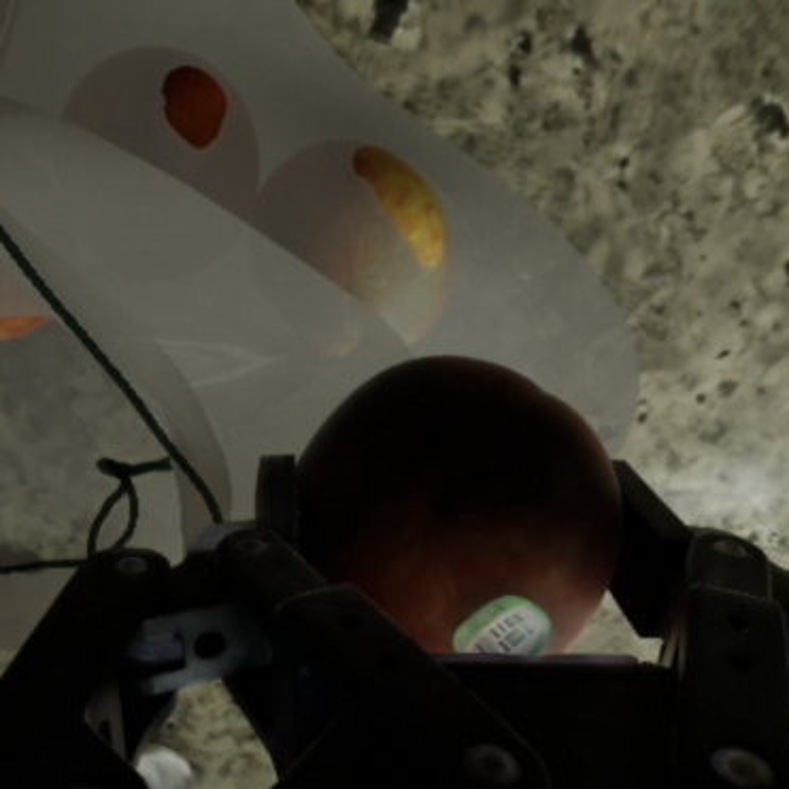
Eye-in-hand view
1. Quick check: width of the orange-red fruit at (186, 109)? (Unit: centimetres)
2.1 centimeters
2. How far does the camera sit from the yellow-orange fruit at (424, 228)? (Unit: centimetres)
23.1 centimeters
